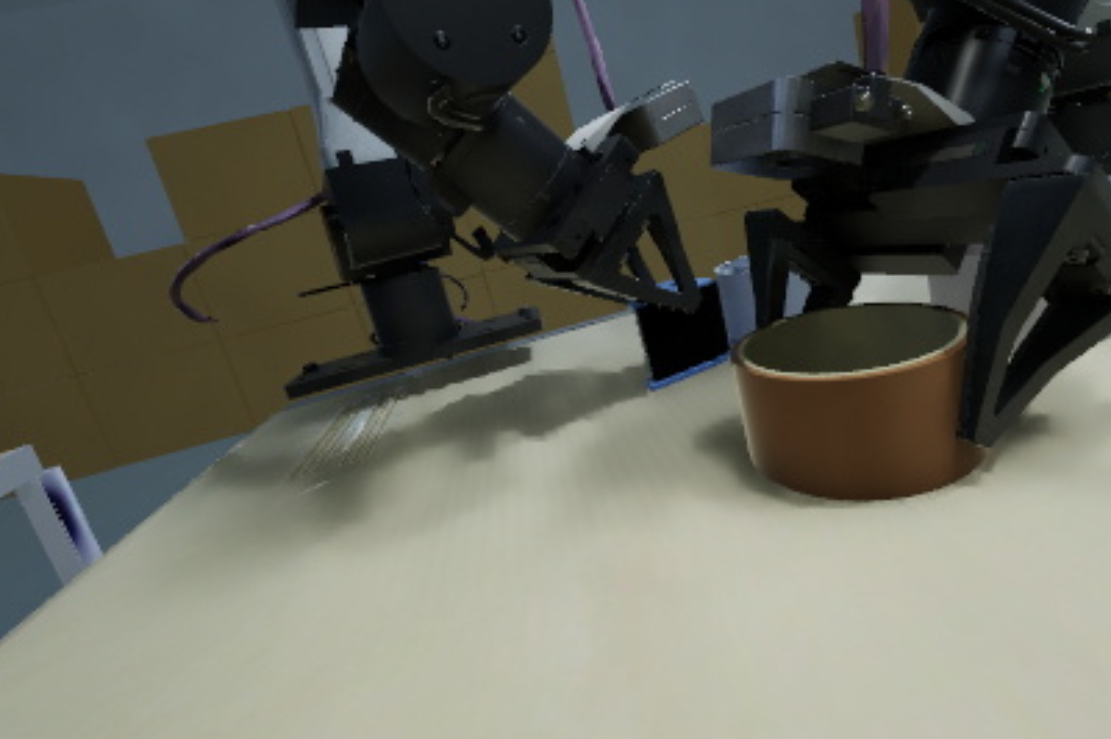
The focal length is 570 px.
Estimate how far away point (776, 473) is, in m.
0.204
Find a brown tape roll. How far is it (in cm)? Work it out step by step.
Pixel: (826, 401)
Endpoints: (744, 423), (960, 386)
Size in the image = √((960 - 744)² + (423 - 386)²) = 219 px
True size ≈ 7.2 cm
Distance = focal length × true size / size in the image = 570 × 7.2 / 219 = 18.7 cm
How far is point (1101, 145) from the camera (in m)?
0.535
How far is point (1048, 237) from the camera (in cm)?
15.9
